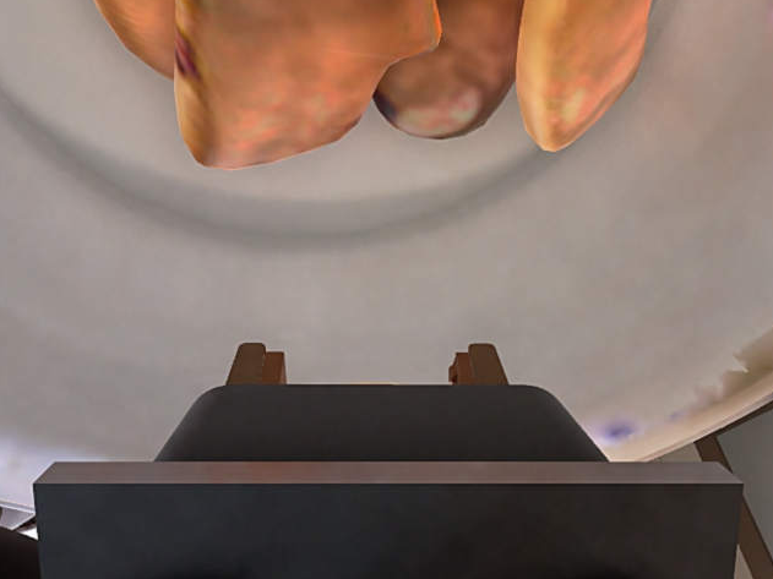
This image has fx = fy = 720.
Quick one: is the chicken wing at pixel (257, 22) leftward of the tool tip?
Answer:
Yes.
Approach-axis distance from fingertips to the chicken wing at pixel (257, 22), please.
Answer:
48 millimetres ahead.
